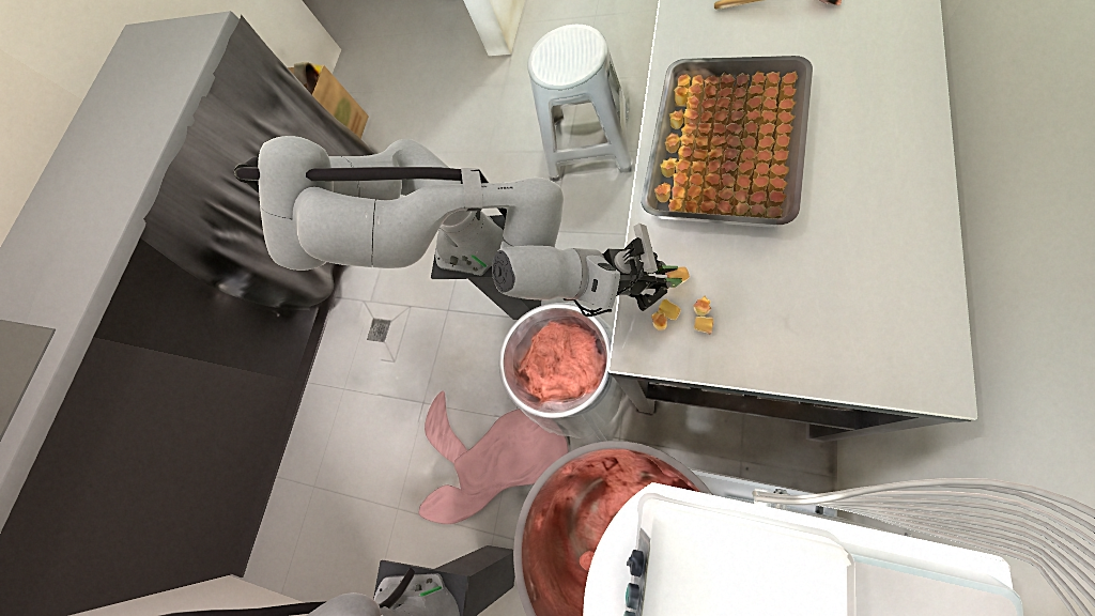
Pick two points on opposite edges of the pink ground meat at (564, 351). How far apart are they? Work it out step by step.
Physical size ≈ 27.8 cm
Edge pixels: (518, 397), (593, 323)
Size in the image = sqrt((593 - 518)^2 + (397 - 323)^2) = 105 px
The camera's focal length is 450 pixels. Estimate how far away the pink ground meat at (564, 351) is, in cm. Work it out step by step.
Distance = focal length * physical size / size in the image = 450 * 27.8 / 105 = 119.1 cm
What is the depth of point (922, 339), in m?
0.766
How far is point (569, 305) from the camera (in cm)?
119.6
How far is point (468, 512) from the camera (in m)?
1.647
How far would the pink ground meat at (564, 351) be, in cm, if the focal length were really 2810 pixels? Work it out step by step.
Distance = focal length * physical size / size in the image = 2810 * 27.8 / 105 = 744.0 cm
